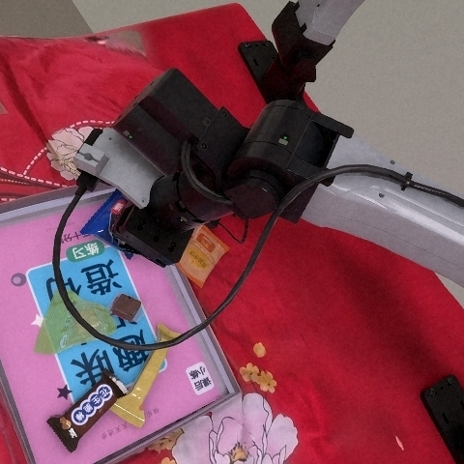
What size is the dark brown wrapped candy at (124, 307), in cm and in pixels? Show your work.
Actual size ≈ 4.2 cm
Edge pixels: (111, 301), (143, 315)
Apparent size = √((143 − 111)² + (315 − 301)²) = 35 px
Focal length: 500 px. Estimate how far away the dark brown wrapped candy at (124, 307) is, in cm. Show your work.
Depth = focal length × actual size / apparent size = 500 × 4.2 / 35 = 60.0 cm
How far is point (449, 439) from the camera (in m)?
0.684
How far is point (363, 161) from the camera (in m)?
0.364
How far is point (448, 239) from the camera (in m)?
0.354
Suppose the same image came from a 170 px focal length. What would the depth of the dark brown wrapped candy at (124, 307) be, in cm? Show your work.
Depth = focal length × actual size / apparent size = 170 × 4.2 / 35 = 20.4 cm
